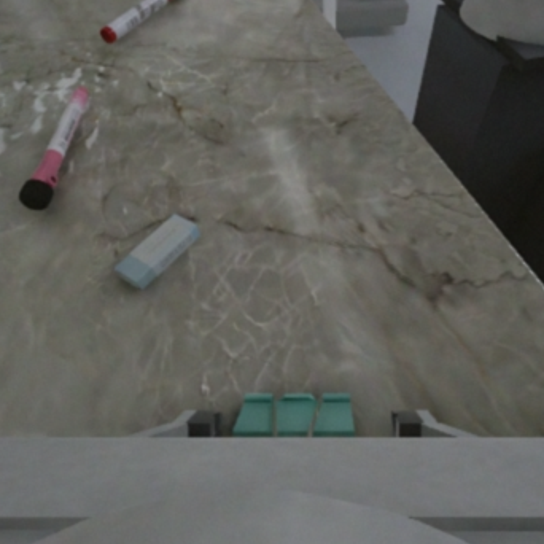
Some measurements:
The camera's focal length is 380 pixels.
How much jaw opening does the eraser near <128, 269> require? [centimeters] 2.2 centimeters
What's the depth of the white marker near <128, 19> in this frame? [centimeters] 39.0 centimeters
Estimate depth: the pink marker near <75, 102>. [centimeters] 31.0 centimeters
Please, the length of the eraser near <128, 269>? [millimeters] 51 millimeters
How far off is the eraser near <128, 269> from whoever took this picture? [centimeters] 21.8 centimeters
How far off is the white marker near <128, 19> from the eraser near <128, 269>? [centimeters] 32.4 centimeters
